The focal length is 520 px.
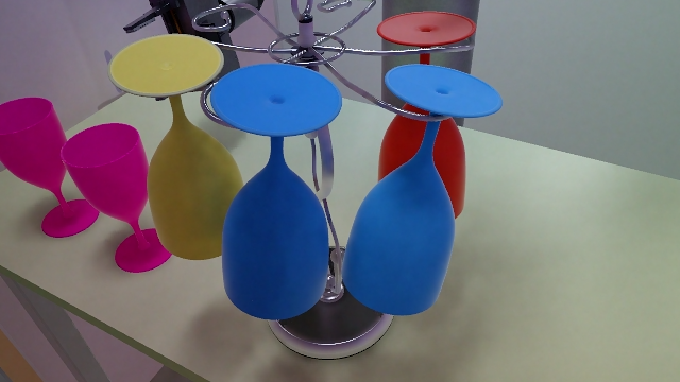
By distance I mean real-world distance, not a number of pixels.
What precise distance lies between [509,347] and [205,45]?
16.36 inches

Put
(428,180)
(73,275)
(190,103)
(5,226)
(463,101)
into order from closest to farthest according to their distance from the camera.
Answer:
(463,101), (428,180), (73,275), (5,226), (190,103)

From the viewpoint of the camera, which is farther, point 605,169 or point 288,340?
point 605,169

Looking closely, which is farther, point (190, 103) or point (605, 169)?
point (190, 103)

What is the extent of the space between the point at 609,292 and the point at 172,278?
0.507 m

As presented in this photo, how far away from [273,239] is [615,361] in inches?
15.52

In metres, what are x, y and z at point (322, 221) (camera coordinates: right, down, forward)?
(-0.012, 0.021, 0.361)

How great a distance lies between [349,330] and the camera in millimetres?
539

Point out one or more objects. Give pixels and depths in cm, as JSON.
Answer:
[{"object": "yellow wine glass", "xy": [186, 172], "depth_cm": 38.8}, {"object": "red wine glass", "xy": [414, 24], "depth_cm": 40.8}, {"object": "blue wine glass", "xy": [274, 206], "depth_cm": 33.3}, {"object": "pink wine glass", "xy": [112, 183], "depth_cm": 54.3}]

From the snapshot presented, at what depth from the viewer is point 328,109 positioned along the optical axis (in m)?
0.294

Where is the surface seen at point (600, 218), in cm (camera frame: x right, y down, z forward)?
(33.8, 3.5, 67.2)

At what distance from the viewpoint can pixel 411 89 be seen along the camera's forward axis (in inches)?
12.62

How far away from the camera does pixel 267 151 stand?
81.5cm

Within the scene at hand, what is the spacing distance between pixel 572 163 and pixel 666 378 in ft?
1.107

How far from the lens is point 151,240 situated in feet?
2.199

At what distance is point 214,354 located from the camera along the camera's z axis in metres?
0.546

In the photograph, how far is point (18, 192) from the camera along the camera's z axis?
0.764 meters

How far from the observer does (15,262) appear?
25.92 inches
